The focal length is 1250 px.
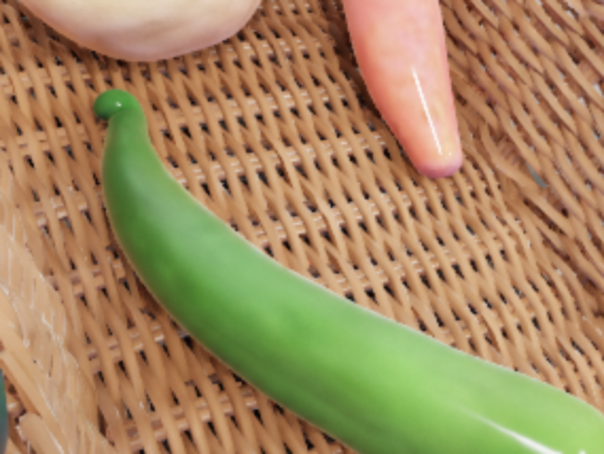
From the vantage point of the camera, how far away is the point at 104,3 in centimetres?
30.2

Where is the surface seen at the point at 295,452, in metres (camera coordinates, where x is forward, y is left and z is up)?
(0.268, 0.001, -0.047)

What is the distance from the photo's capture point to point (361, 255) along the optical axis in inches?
12.17

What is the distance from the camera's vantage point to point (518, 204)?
13.17 inches

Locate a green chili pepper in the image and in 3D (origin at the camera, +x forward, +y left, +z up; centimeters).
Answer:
(522, 433), at (24.3, -4.3, -4.0)

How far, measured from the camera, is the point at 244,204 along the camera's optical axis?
1.042ft

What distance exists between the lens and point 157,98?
335 mm

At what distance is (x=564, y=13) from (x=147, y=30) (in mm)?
111

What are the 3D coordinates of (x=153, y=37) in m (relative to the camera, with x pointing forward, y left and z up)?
(0.315, 0.036, 0.047)

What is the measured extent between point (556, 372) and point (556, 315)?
0.019 meters

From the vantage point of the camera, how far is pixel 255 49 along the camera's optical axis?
0.355 metres

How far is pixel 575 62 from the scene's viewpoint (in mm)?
333

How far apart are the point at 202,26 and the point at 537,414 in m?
0.136

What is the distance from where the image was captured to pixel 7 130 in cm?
31.7

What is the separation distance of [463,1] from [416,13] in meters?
0.039
